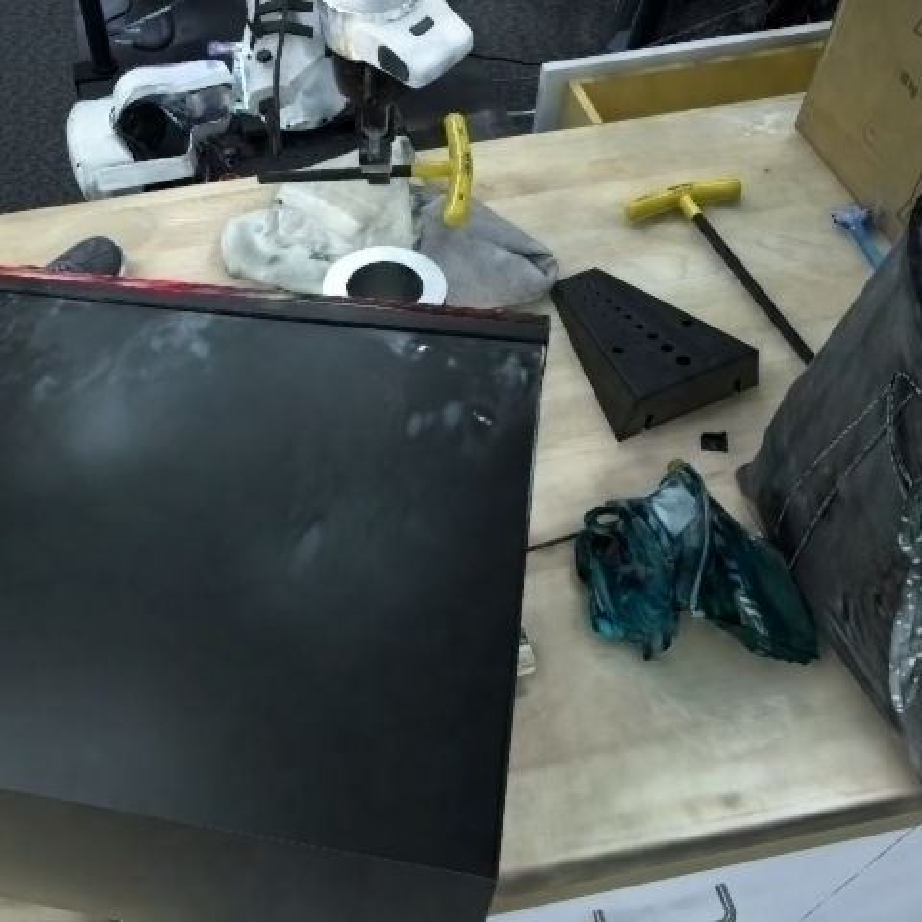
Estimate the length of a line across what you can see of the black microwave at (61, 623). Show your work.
True span ≈ 39.1 cm
Edges: (35, 904), (94, 274)
Span in pixels = √((94 − 35)² + (904 − 274)²) = 633 px
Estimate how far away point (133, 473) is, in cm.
56.0
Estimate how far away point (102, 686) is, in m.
0.486
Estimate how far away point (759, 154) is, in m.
1.161
